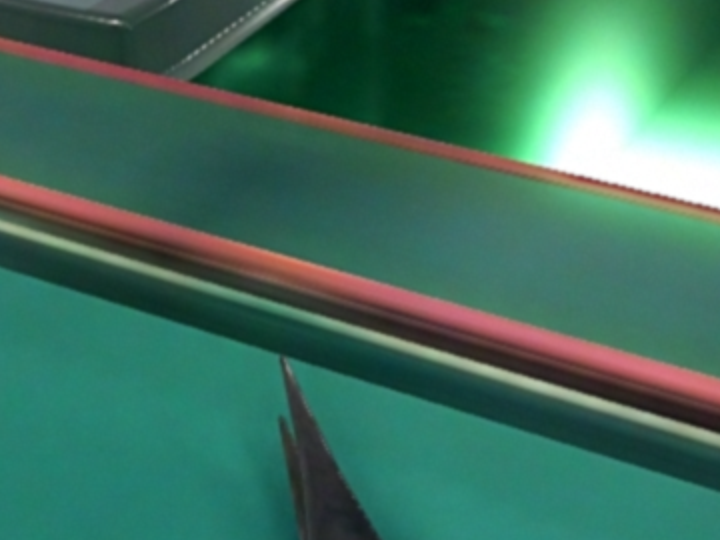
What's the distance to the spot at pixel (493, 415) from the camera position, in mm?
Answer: 171 millimeters, roughly.
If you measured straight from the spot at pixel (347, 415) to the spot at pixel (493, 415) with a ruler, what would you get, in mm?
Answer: Around 15 millimeters, point to point.
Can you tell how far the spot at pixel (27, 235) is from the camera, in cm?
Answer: Roughly 19.0 centimeters from the viewpoint.
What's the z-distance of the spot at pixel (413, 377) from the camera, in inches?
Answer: Estimated at 6.8 inches.
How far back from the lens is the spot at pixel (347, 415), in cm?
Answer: The spot at pixel (347, 415) sits about 17.1 centimeters away.
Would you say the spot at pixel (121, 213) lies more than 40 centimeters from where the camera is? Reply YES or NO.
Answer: NO
